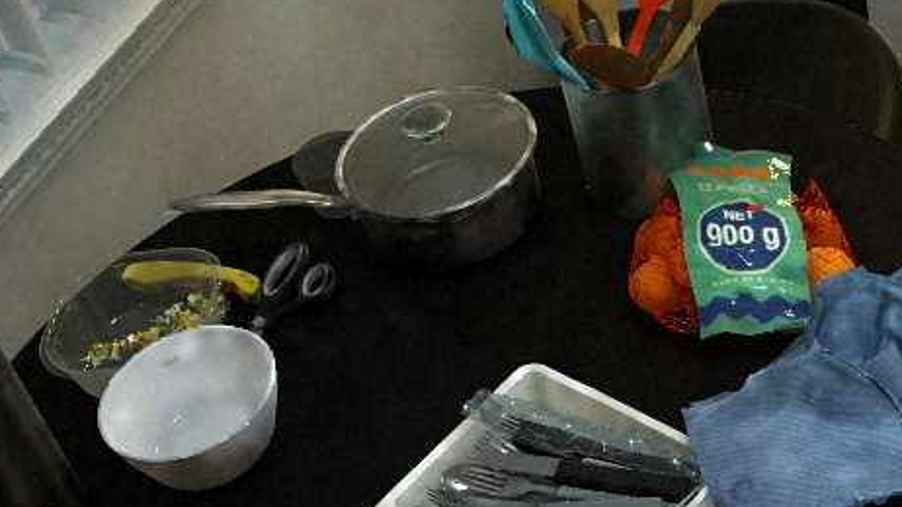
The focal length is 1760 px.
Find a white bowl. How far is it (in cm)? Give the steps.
Position in the image: (176, 408)
Opposite edges: (99, 407), (274, 407)
Apparent size = 274 - 99 = 175 px
Physical size ≈ 16.1 cm
Distance = focal length * physical size / apparent size = 1760 * 16.1 / 175 = 161.9 cm
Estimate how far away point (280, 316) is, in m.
1.699
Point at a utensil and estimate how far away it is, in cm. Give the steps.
Position in the image: (522, 465)
Opposite edges: (472, 459), (690, 489)
Apparent size = sqrt((690 - 472)^2 + (489 - 459)^2) = 220 px
Physical size ≈ 19.1 cm
Distance = focal length * physical size / apparent size = 1760 * 19.1 / 220 = 152.8 cm
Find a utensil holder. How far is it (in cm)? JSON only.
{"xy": [658, 125], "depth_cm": 163.3}
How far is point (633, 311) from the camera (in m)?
1.620
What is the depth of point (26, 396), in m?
1.493
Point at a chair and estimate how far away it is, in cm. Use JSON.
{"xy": [836, 77], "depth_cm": 224.6}
